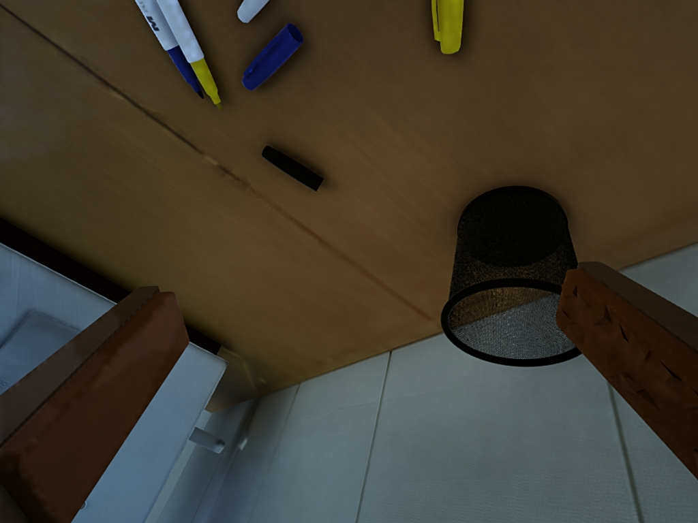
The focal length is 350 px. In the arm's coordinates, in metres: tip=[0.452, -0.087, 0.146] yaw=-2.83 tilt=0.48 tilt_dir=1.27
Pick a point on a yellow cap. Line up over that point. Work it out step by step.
Yellow cap: at (454, 14)
Where the gripper would land: (446, 27)
Offset right in the image ≈ 0.003 m
Offset up in the image ≈ 0.006 m
Image right, in the arm's axes = (cos(yaw), sin(yaw)) = (cos(-2.83), sin(-2.83)) = (-0.952, -0.307)
Image up, in the arm's axes = (-sin(yaw), cos(yaw)) = (0.307, -0.952)
Move = offset right × image right + offset up × image up = 0.003 × (-0.952, -0.307) + 0.006 × (0.307, -0.952) = (-0.001, -0.007) m
Goal = tip + move = (0.452, -0.087) + (-0.001, -0.007) = (0.451, -0.094) m
Distance to move = √((-0.001)² + (-0.007)²) = 0.007 m
Lined up to begin with (within 0.02 m)? 0.007 < 0.02, so yes
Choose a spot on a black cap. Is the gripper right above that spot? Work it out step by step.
Black cap: at (289, 163)
Where the gripper would land: (446, 27)
Offset right in the image ≈ -0.110 m
Offset up in the image ≈ -0.094 m
Image right, in the arm's axes = (cos(yaw), sin(yaw)) = (cos(-2.83), sin(-2.83)) = (-0.952, -0.307)
Image up, in the arm's axes = (-sin(yaw), cos(yaw)) = (0.307, -0.952)
Move = offset right × image right + offset up × image up = -0.110 × (-0.952, -0.307) + (-0.094) × (0.307, -0.952) = (0.076, 0.123) m
Goal = tip + move = (0.452, -0.087) + (0.076, 0.123) = (0.528, 0.036) m
Distance to move = √(0.076² + 0.123²) = 0.145 m
Lined up (within 0.02 m)? 0.145 ≥ 0.02, so no
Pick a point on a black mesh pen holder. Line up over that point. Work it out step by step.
Black mesh pen holder: at (528, 220)
Where the gripper would land: (446, 27)
Offset right in the image ≈ 0.068 m
Offset up in the image ≈ -0.102 m
Image right, in the arm's axes = (cos(yaw), sin(yaw)) = (cos(-2.83), sin(-2.83)) = (-0.952, -0.307)
Image up, in the arm's axes = (-sin(yaw), cos(yaw)) = (0.307, -0.952)
Move = offset right × image right + offset up × image up = 0.068 × (-0.952, -0.307) + (-0.102) × (0.307, -0.952) = (-0.096, 0.076) m
Goal = tip + move = (0.452, -0.087) + (-0.096, 0.076) = (0.356, -0.011) m
Distance to move = √((-0.096)² + 0.076²) = 0.122 m
Lined up to begin with (within 0.02 m)? 0.122 ≥ 0.02, so no
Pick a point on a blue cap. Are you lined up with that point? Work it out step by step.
Blue cap: at (284, 48)
Where the gripper would land: (446, 27)
Offset right in the image ≈ -0.097 m
Offset up in the image ≈ -0.011 m
Image right, in the arm's axes = (cos(yaw), sin(yaw)) = (cos(-2.83), sin(-2.83)) = (-0.952, -0.307)
Image up, in the arm's axes = (-sin(yaw), cos(yaw)) = (0.307, -0.952)
Move = offset right × image right + offset up × image up = -0.097 × (-0.952, -0.307) + (-0.011) × (0.307, -0.952) = (0.089, 0.040) m
Goal = tip + move = (0.452, -0.087) + (0.089, 0.040) = (0.541, -0.047) m
Distance to move = √(0.089² + 0.040²) = 0.098 m
Lined up (within 0.02 m)? 0.098 ≥ 0.02, so no
